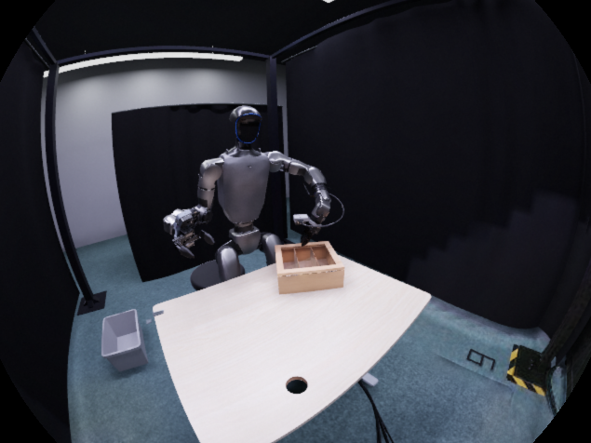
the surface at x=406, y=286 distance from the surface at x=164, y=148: 204.5 cm.
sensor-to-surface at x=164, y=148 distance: 168.9 cm.
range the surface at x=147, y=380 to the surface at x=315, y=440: 95.2 cm.
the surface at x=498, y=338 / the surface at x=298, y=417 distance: 155.0 cm.
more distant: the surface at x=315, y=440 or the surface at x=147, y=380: The surface at x=147, y=380.
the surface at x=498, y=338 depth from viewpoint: 92.6 cm.
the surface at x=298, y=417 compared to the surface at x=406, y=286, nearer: The surface at x=298, y=417.
